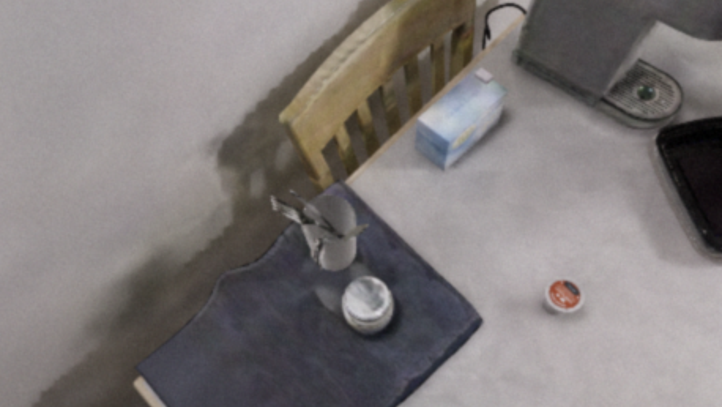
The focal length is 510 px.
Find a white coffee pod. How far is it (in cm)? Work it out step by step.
Position in the image: (558, 300)
Endpoints: (543, 296), (584, 296)
Span in the image = 584 - 543 = 41 px
Physical span ≈ 5.3 cm
Depth = focal length * physical span / span in the image = 510 * 5.3 / 41 = 65.9 cm
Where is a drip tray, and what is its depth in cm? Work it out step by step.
Position in the image: (647, 95)
Endpoints: (620, 126), (669, 74)
Span in the image = sqrt((669 - 620)^2 + (126 - 74)^2) = 71 px
Physical span ≈ 11.3 cm
Depth = focal length * physical span / span in the image = 510 * 11.3 / 71 = 81.2 cm
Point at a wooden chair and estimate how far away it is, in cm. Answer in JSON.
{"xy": [328, 103], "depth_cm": 79.9}
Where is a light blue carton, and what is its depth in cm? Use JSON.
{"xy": [461, 119], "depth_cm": 78.2}
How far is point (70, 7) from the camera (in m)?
0.53
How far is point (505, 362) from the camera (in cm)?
72.2
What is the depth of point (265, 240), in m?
1.20
